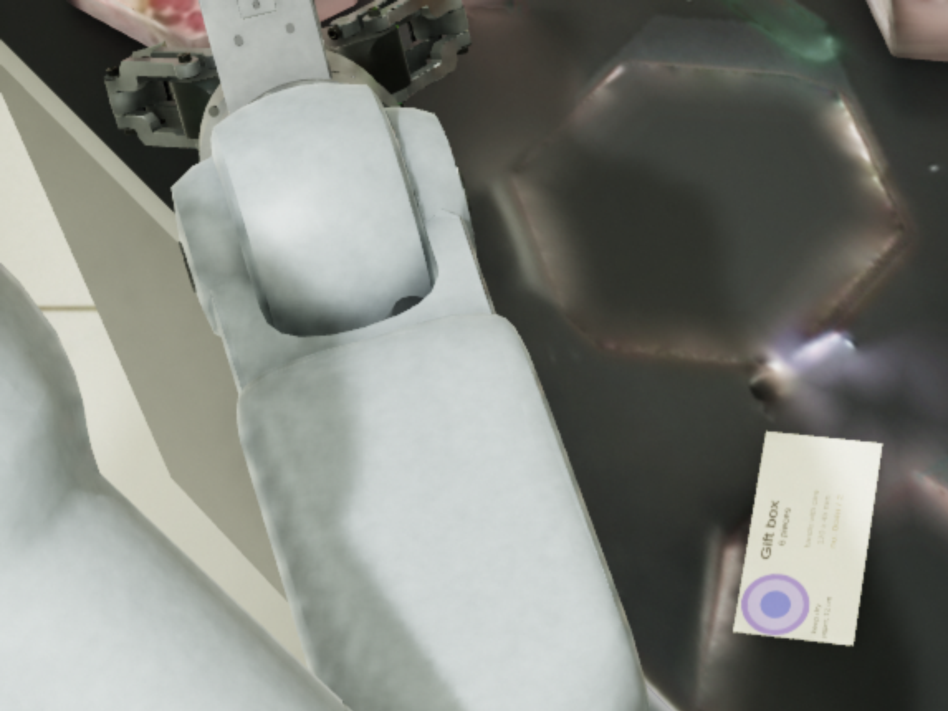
viewer distance to the white paper card at pixel (831, 524): 4.0 ft.
